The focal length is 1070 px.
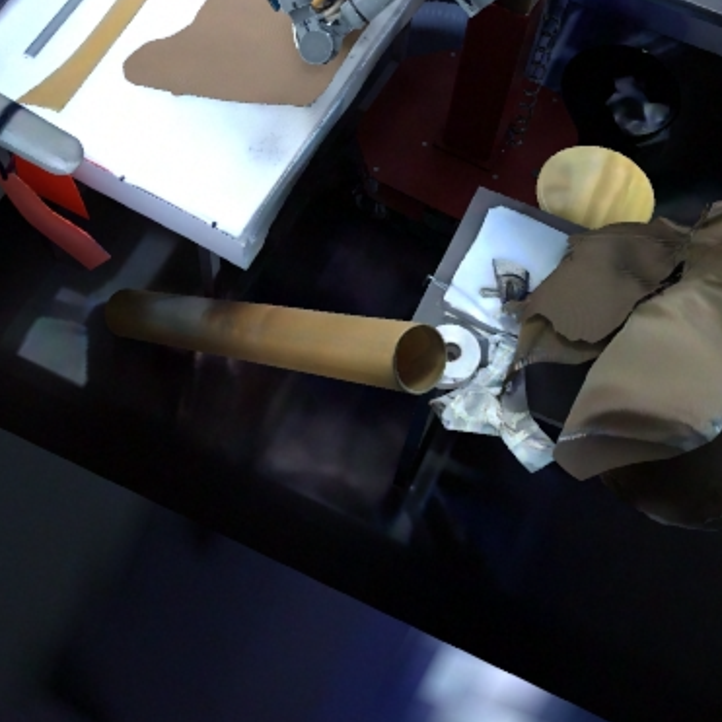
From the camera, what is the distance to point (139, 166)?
217.8 cm

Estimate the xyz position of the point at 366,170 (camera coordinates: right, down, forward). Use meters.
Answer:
(0.016, -0.515, 2.868)

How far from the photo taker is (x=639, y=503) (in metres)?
1.899

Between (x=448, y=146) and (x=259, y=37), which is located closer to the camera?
(x=259, y=37)

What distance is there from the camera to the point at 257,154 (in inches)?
87.01

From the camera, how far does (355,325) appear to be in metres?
2.033

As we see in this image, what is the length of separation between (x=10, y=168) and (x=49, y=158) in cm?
16.0

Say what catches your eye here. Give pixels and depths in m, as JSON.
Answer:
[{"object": "brown cardboard tube", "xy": [347, 359], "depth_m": 2.019}]

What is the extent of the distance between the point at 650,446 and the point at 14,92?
58.72 inches

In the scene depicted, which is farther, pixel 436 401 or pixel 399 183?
pixel 399 183

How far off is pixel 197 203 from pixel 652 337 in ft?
3.056

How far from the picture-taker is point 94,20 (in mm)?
2338

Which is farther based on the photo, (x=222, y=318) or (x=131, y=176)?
(x=222, y=318)

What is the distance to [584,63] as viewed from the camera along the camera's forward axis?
317.7cm

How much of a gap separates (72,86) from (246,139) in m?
0.396

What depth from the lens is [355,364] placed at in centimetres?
200.5

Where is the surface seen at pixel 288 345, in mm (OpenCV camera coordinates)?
(-146, -32, 2164)

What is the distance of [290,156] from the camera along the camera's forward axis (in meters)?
2.213
